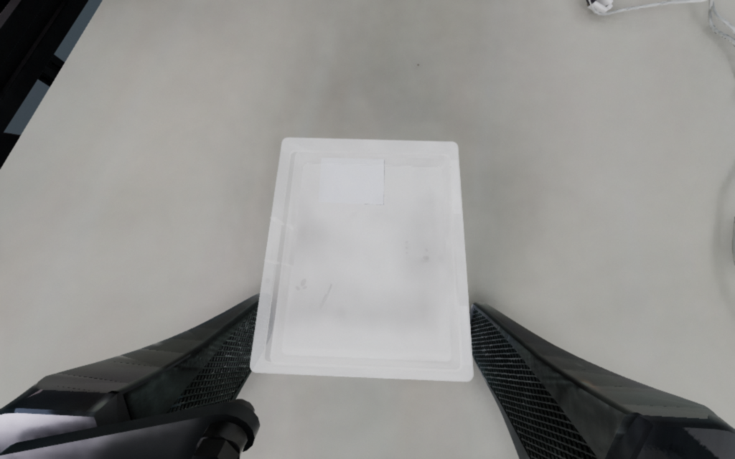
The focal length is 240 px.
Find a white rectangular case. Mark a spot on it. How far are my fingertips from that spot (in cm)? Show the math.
Where the fingertips would meet: pixel (370, 315), depth ≈ 11.7 cm
White rectangular case: pixel (382, 218), depth ≈ 10.8 cm
Ahead = object depth - fingertip depth = 10.8 - 11.7 = -0.9 cm
Right of the fingertips ≈ 0.5 cm
Down from the fingertips ≈ -4.7 cm
Distance = √(ahead² + right² + down²) = √((-0.9)² + 0.5² + (-4.7)²) = 4.8 cm
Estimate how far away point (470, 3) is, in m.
0.178
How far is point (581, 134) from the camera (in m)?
0.150
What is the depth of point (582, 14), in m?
0.175
